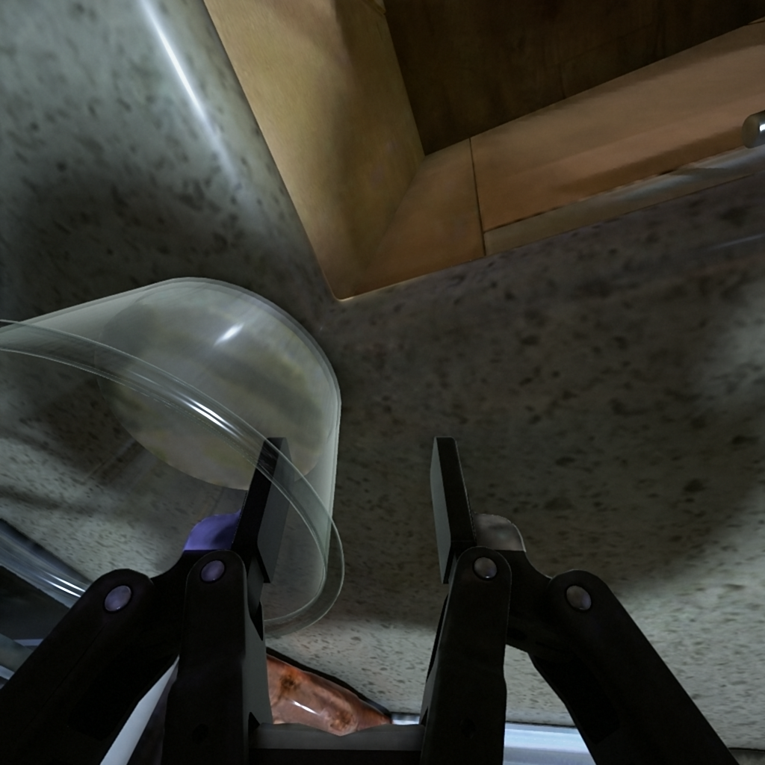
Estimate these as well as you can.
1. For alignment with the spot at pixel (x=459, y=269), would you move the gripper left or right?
right
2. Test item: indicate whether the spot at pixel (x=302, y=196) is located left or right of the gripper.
left
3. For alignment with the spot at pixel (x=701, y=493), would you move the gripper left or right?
right
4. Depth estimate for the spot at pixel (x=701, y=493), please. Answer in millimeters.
167
